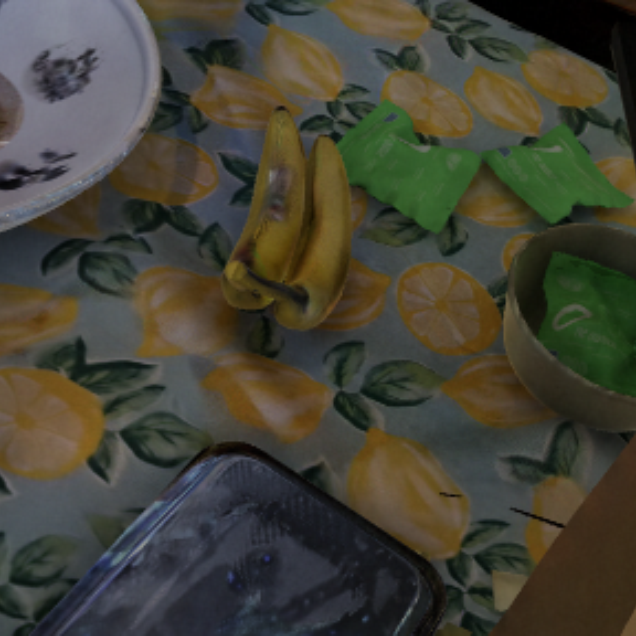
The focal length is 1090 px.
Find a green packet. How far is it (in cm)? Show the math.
Location: (429, 177)
Opposite edges: (349, 130), (458, 196)
Size in the image = sqrt((458 - 349)^2 + (196 - 130)^2) = 127 px
Physical size: about 9.6 cm
Depth = focal length * physical size / size in the image = 1090 * 9.6 / 127 = 82.4 cm
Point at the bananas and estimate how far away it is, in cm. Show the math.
Location: (314, 250)
Opposite edges: (252, 207), (350, 237)
Size in the image = sqrt((350 - 252)^2 + (237 - 207)^2) = 102 px
Physical size: about 6.7 cm
Depth = focal length * physical size / size in the image = 1090 * 6.7 / 102 = 71.6 cm
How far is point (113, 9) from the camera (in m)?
0.767
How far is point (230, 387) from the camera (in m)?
0.639
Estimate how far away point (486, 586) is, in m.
0.598
